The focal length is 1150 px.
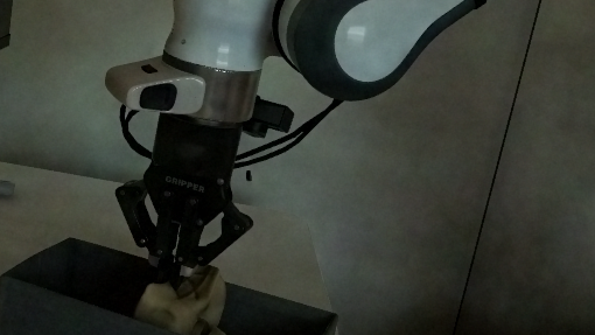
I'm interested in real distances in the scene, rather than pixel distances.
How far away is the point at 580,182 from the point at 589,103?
0.14 meters

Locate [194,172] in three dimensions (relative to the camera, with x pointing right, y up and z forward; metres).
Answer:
(-0.090, -0.004, 0.999)

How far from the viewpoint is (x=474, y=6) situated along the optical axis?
3.131 ft

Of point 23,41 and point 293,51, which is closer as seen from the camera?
point 293,51

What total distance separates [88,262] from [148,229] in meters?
0.12

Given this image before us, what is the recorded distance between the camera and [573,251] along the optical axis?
6.926 feet

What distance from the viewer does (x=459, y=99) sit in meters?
2.01

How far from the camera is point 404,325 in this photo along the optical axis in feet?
6.96

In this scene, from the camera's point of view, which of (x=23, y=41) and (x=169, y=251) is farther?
(x=23, y=41)

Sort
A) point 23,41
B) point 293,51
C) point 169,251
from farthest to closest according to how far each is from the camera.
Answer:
point 23,41 > point 169,251 > point 293,51

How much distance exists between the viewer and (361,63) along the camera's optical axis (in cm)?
91.1

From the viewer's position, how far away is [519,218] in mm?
2084

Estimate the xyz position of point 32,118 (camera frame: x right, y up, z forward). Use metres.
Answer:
(-0.454, 0.084, 1.952)

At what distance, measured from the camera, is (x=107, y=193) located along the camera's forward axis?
1.74m

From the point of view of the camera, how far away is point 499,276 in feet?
6.93

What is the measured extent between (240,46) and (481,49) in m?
1.08

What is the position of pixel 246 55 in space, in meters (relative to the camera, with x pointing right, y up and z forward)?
(-0.043, 0.095, 0.978)

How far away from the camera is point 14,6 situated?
1.90 metres

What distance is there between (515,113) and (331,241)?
1.278 feet

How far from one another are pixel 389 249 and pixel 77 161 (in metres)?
0.57

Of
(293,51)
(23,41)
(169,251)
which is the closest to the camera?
(293,51)

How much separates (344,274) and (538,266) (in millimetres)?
350
